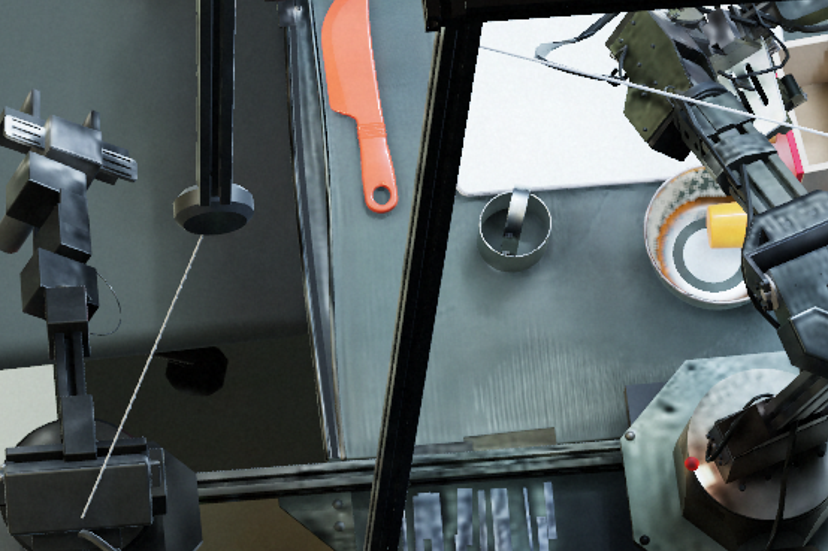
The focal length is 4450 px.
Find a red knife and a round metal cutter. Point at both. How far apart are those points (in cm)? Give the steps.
Red knife: pixel (337, 42), depth ≈ 358.9 cm
Round metal cutter: pixel (514, 223), depth ≈ 348.5 cm
Offset across the image ≈ 21.2 cm
Depth offset = 358.9 - 348.5 = 10.4 cm
Straight-line distance = sqrt(offset across the image^2 + depth offset^2) = sqrt(21.2^2 + 10.4^2) = 23.6 cm
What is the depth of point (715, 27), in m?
3.34
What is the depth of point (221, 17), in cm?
252.4
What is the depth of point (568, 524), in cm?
348.0
